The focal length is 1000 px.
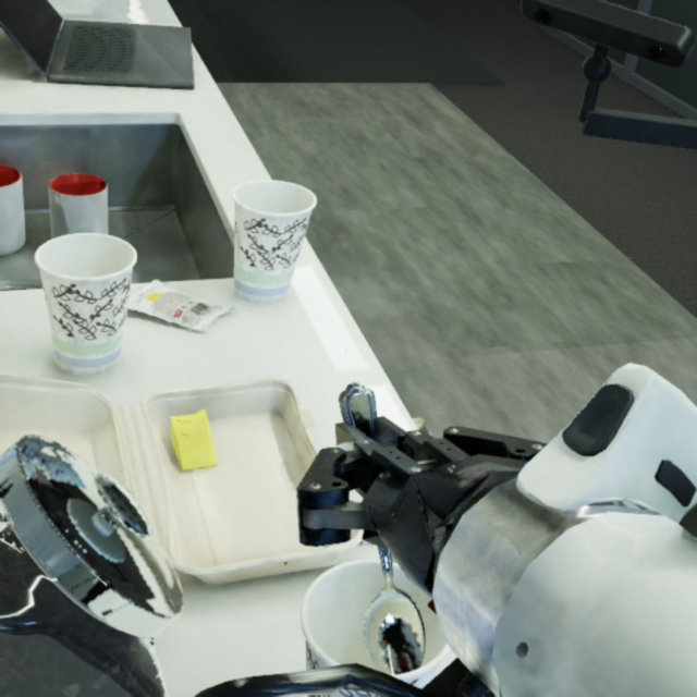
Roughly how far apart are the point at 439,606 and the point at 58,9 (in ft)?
6.312

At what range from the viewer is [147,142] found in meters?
1.585

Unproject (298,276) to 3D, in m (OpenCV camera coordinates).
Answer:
(-0.057, -0.083, 1.145)

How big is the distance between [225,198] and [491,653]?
1.038 metres

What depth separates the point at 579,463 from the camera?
357 mm

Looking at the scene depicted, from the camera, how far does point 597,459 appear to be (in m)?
0.353

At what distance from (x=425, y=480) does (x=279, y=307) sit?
26.74 inches

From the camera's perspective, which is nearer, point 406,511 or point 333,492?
point 406,511

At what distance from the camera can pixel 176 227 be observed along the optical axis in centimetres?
159.7

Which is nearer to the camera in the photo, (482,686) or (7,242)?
(482,686)

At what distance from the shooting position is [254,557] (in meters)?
0.753

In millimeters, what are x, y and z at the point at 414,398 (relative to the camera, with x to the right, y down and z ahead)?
(165, 124, 2507)

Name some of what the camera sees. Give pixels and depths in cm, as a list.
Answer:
- sachet (200, 314): 104.2 cm
- yellow block (198, 455): 83.8 cm
- coffee cup (265, 210): 109.7 cm
- laptop (111, 44): 179.4 cm
- silver spoon (403, 632): 57.2 cm

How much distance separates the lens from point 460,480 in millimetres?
404

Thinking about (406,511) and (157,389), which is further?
(157,389)

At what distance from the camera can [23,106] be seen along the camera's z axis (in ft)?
5.012

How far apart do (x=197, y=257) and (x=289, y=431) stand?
2.225 feet

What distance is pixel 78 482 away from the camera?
54.9 cm
